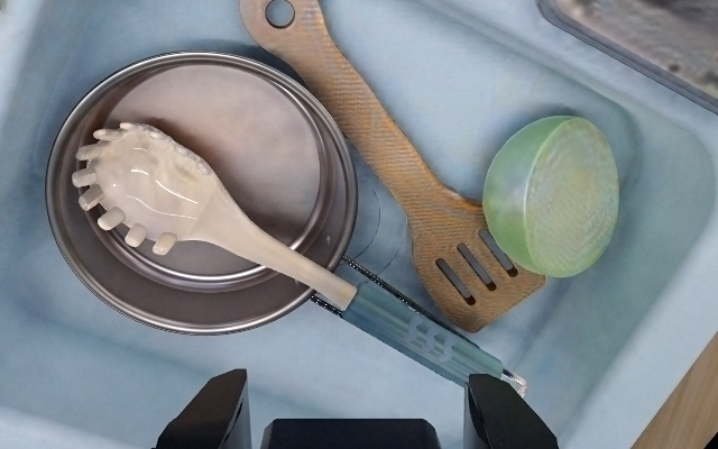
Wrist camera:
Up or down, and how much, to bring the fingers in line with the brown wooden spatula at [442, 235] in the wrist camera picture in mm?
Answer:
18 mm up.
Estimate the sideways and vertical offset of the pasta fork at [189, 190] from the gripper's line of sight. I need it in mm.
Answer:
58 mm to the left and 40 mm up.
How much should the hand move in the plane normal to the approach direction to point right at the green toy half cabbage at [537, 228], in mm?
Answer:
60 mm to the right and 31 mm up.
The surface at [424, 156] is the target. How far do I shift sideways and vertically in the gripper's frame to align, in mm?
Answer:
25 mm to the right and 47 mm up.
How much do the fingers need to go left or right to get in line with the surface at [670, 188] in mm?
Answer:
110 mm to the right.
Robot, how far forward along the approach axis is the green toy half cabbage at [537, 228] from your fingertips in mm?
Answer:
60 mm.
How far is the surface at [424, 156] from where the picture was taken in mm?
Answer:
270 mm.
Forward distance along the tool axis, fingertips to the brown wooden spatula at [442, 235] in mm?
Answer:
93 mm.
